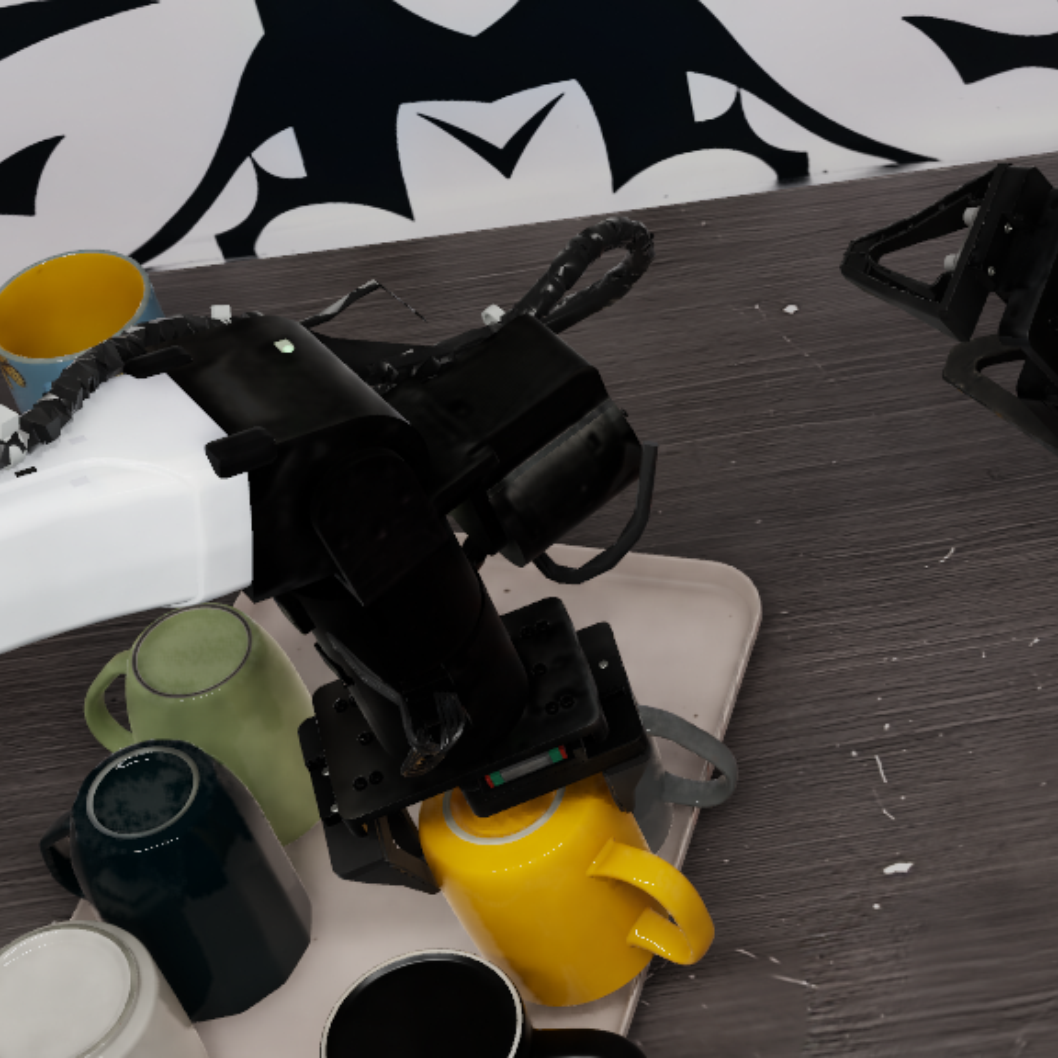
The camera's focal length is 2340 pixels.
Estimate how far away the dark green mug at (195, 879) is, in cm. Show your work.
Physical size ≈ 13.0 cm
Endpoints: (92, 771), (289, 977)
Apparent size = √((289 − 92)² + (977 − 771)²) = 285 px
Depth = focal length × physical size / apparent size = 2340 × 13.0 / 285 = 106.7 cm
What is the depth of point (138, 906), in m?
0.967
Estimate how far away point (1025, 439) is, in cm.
123.7
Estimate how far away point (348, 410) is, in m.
0.721
